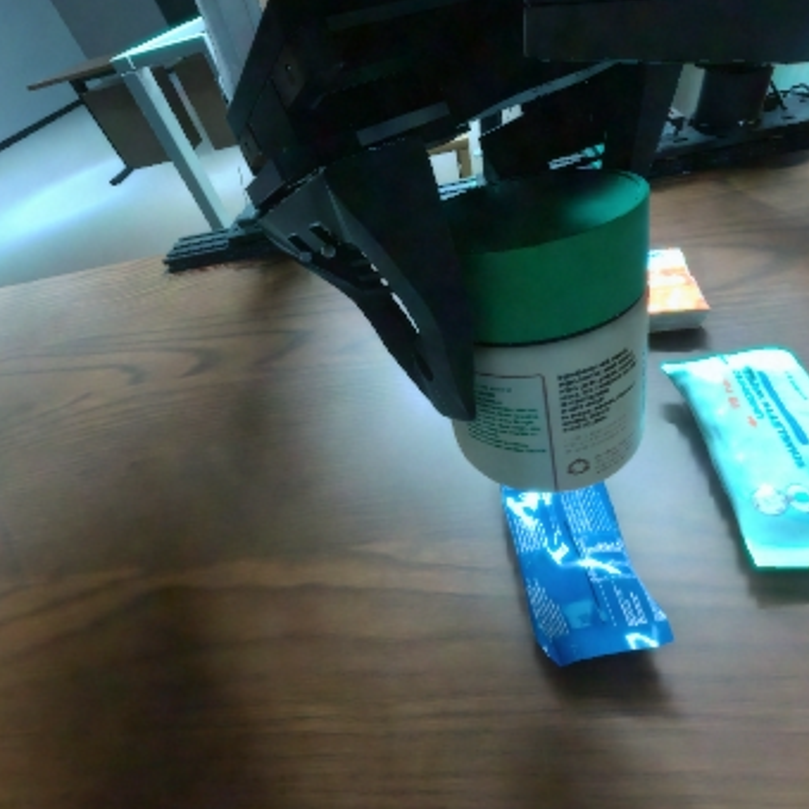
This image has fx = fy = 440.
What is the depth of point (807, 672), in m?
0.194
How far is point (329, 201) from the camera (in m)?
0.082
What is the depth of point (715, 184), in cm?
47.5
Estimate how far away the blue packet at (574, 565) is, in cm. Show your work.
Actual size ~ 5.3 cm
Endpoints: (523, 578), (628, 552)
Size in pixels = sqrt((628 - 523)**2 + (578 - 552)**2) = 108 px
Distance from the camera = focal length * actual size / size in pixels = 440 * 5.3 / 108 = 21.6 cm
